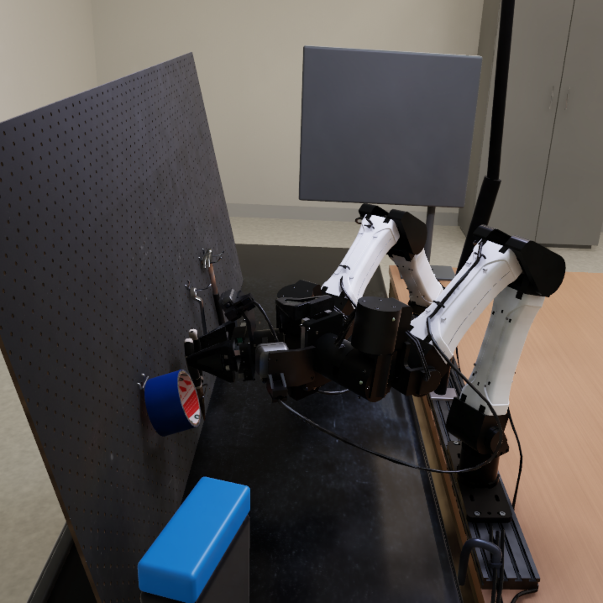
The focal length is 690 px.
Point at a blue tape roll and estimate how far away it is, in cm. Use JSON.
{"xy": [172, 401], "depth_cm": 93.2}
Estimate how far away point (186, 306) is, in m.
1.260
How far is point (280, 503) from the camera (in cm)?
106.8
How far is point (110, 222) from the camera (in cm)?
93.4
